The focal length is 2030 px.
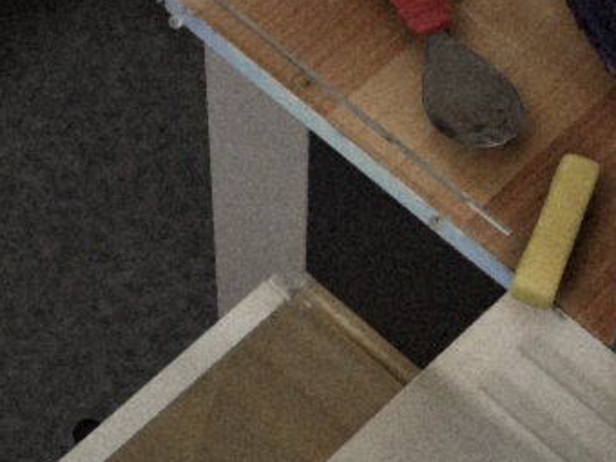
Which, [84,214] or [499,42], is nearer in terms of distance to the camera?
[499,42]

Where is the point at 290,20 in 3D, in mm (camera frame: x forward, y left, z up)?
(698, 6, 72)

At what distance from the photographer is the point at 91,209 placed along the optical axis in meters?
1.36

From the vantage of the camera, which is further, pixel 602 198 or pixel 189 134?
pixel 189 134

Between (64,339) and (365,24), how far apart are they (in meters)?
0.65

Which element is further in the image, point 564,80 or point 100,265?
point 100,265

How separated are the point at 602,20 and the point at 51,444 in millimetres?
667

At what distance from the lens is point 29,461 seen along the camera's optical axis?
1267mm

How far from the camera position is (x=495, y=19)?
700mm

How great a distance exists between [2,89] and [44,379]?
227 mm

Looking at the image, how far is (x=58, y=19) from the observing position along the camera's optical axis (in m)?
1.44

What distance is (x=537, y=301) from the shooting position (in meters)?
0.64

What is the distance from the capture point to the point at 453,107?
67.8 centimetres

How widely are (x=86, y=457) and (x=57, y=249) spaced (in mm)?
615

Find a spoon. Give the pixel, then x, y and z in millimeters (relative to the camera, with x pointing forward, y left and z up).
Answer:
[452,107], at (678, -48, 41)

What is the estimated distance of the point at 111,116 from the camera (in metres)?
1.40

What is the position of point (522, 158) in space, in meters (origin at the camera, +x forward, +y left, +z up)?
(0.670, -0.071, 0.024)

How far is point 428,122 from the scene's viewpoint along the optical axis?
26.67 inches
